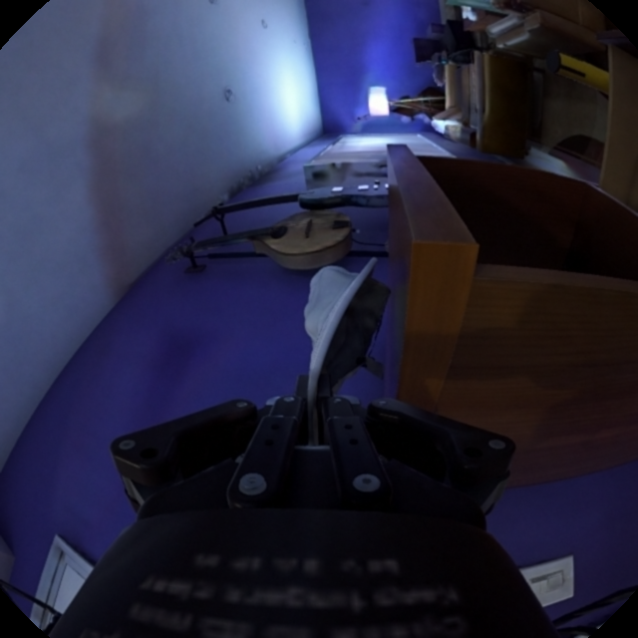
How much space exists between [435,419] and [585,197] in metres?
0.560

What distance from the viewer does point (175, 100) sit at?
109.4cm

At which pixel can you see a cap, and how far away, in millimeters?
[348, 335], 358 millimeters

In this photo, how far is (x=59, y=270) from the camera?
0.688 metres

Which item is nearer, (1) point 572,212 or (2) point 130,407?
(1) point 572,212

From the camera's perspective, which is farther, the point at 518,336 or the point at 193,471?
the point at 518,336

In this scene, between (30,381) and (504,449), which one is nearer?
(504,449)

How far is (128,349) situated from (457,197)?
3.052 ft

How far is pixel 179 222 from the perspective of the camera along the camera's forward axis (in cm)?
133.9

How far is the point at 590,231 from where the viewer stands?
0.330 metres

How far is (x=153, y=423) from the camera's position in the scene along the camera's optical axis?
54.3 centimetres

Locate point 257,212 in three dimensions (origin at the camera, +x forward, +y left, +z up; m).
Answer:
(1.488, 0.338, 0.585)

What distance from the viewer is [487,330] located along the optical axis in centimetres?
14.7

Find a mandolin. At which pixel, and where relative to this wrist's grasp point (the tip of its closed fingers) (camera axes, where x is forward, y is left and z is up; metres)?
[314,242], offset (0.657, 0.011, 0.262)

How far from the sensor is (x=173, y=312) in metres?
0.858

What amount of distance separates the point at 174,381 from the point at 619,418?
0.830m

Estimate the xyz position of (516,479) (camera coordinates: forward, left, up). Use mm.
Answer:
(311, -296, -241)

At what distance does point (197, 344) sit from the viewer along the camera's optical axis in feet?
2.385

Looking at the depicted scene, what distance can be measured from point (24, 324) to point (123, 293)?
0.475 metres
